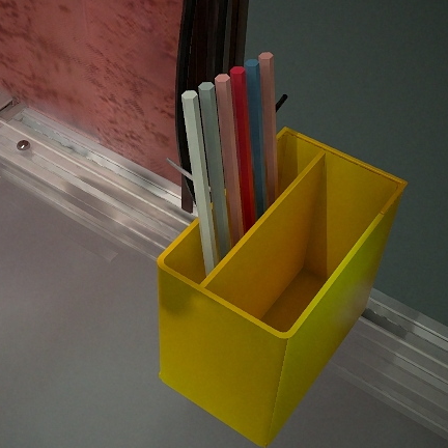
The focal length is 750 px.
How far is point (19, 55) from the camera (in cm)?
61.4
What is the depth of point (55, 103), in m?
0.626
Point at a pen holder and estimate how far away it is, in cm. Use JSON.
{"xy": [243, 364], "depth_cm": 38.8}
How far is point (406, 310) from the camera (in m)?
0.508
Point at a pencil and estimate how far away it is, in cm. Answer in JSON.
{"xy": [211, 141], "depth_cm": 37.1}
